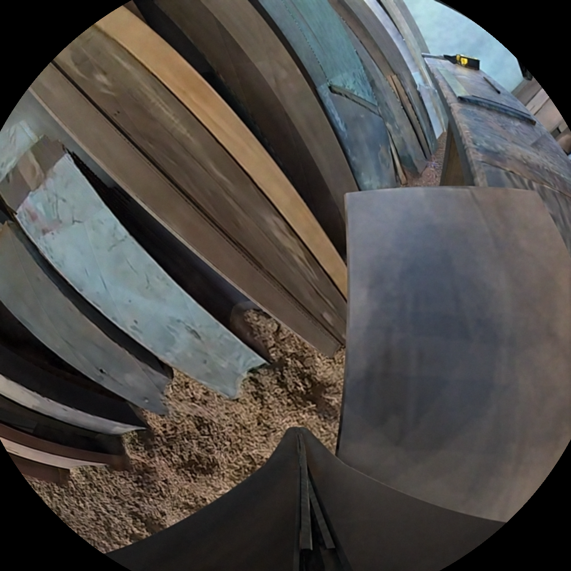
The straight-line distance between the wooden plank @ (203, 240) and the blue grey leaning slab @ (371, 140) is 27.3 in.
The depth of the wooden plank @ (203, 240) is 10.2 in.
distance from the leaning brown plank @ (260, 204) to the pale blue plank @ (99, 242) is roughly 9.9 in
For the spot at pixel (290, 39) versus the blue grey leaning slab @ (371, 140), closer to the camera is the spot at pixel (290, 39).
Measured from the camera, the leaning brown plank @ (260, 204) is 11.1 in away.
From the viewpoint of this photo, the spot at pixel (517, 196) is 2.5 in away.
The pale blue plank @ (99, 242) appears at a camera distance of 9.8 in.
